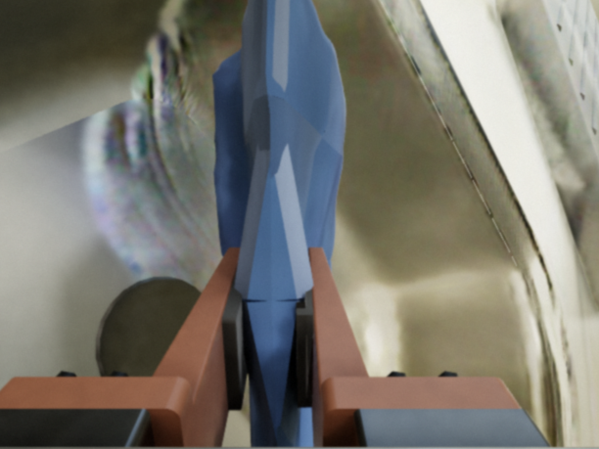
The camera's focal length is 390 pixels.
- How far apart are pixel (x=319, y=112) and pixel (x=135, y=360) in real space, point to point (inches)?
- 8.1 inches
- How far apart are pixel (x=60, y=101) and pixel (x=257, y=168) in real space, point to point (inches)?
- 8.7 inches
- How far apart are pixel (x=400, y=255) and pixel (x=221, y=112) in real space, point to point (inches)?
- 8.8 inches
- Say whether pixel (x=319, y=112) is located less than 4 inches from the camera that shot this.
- no
